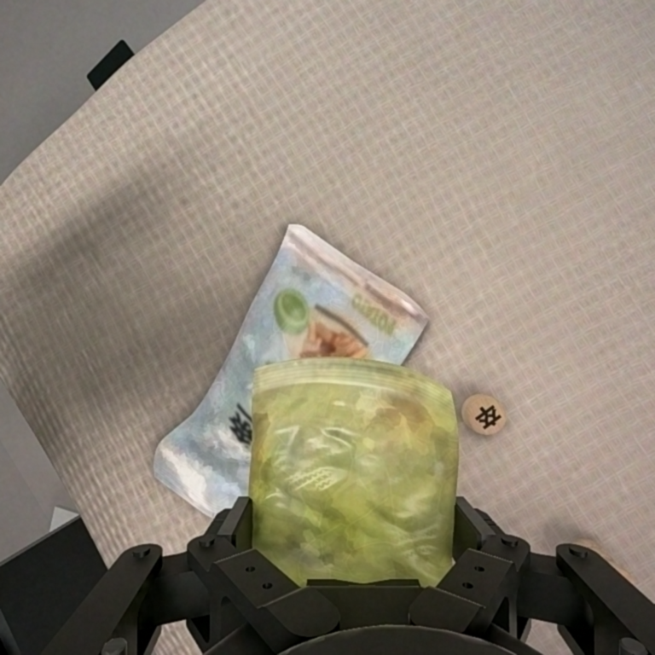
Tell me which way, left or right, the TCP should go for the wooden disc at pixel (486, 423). right
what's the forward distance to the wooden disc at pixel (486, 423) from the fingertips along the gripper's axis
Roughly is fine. 8 cm
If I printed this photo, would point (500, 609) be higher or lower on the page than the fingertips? lower
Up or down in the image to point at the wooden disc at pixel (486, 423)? up
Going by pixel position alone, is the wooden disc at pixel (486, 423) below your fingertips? no
